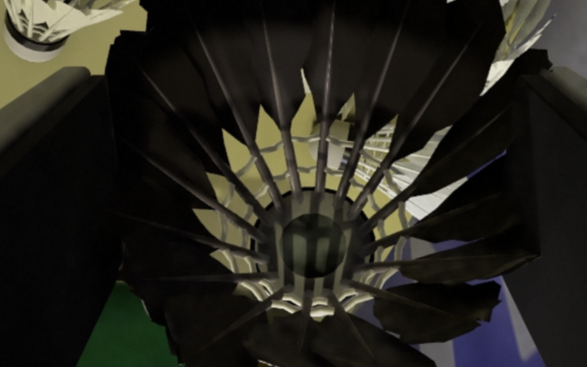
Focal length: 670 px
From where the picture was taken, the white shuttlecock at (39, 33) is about 271 millimeters away.
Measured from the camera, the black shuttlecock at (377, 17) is 105 millimeters away.
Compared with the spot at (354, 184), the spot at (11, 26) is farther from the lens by 141 millimeters.
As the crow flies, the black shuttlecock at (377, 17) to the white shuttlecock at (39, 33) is 205 millimeters.
